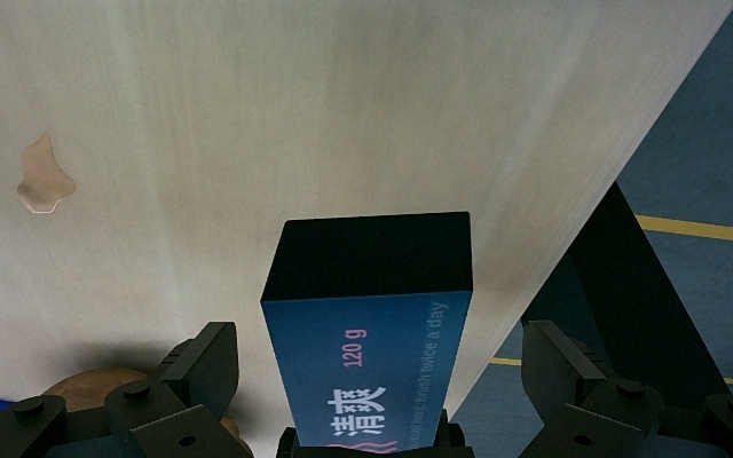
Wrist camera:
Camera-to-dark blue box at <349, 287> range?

12.0 centimeters

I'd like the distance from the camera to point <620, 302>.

57.7 centimeters

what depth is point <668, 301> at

59.9 centimeters

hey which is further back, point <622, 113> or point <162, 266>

point <162, 266>

